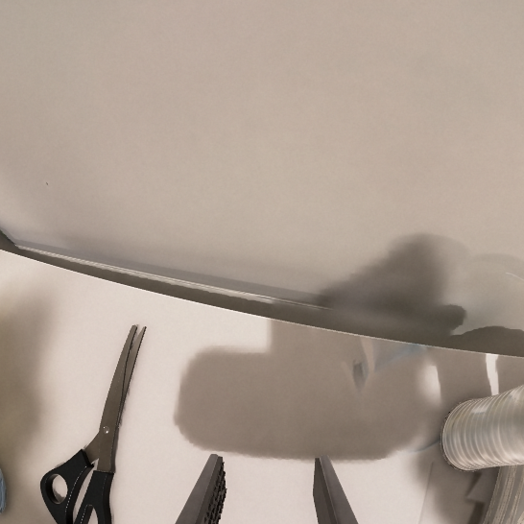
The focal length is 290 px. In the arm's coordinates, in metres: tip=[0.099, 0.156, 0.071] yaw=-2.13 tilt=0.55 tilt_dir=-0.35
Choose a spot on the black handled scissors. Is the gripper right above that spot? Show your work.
Black handled scissors: pixel (102, 481)
Spot straight below the gripper: (279, 469)
Error right in the image ≈ -0.129 m
Error up in the image ≈ -0.026 m
Image right, in the arm's axes = (cos(yaw), sin(yaw)) = (cos(-2.13), sin(-2.13)) = (-0.531, -0.848)
Image up, in the arm's axes = (-sin(yaw), cos(yaw)) = (0.848, -0.531)
Move = error right × image right + error up × image up = -0.129 × (-0.531, -0.848) + (-0.026) × (0.848, -0.531) = (0.046, 0.123) m
New position = tip + move = (0.099, 0.156) + (0.046, 0.123) = (0.145, 0.279) m
Distance to move = √(0.046² + 0.123²) = 0.131 m
Lined up (within 0.02 m)? 0.131 ≥ 0.02, so no
